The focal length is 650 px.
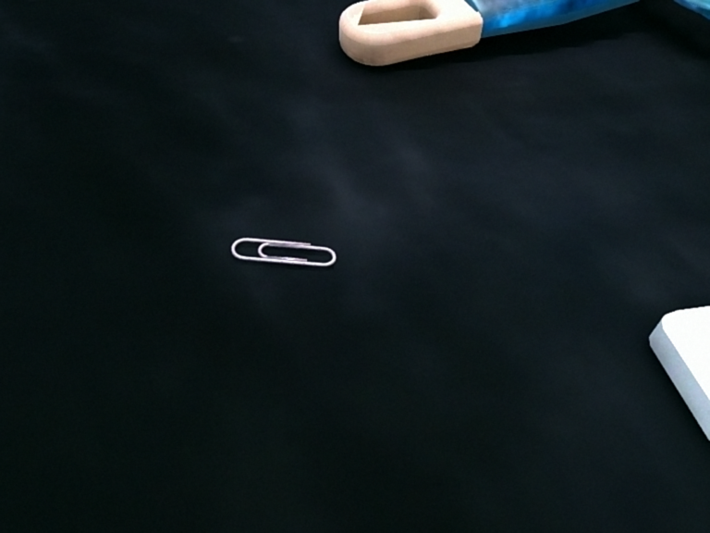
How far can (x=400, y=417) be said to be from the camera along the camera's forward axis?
0.14 m

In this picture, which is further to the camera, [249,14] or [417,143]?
[249,14]

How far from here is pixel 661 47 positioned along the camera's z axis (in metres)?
0.27

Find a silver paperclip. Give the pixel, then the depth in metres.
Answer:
(305, 246), 0.168 metres

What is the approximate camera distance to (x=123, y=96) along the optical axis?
20.7cm

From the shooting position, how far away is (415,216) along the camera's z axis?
0.18 meters

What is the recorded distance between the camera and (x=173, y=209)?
0.573 feet

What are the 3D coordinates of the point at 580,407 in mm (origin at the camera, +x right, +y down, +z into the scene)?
(50, 31, 145)

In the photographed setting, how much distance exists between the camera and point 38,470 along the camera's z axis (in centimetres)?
12.4

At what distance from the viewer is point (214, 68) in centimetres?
22.3

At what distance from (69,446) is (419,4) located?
0.630 feet

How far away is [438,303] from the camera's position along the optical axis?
162 mm

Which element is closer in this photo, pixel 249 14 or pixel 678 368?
pixel 678 368

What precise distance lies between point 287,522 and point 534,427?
2.22 inches

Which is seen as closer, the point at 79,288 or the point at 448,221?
the point at 79,288

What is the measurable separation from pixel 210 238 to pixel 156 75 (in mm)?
79

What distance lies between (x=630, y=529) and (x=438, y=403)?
44 millimetres

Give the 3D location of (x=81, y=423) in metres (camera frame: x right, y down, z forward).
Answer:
(-0.055, 0.031, 0.131)
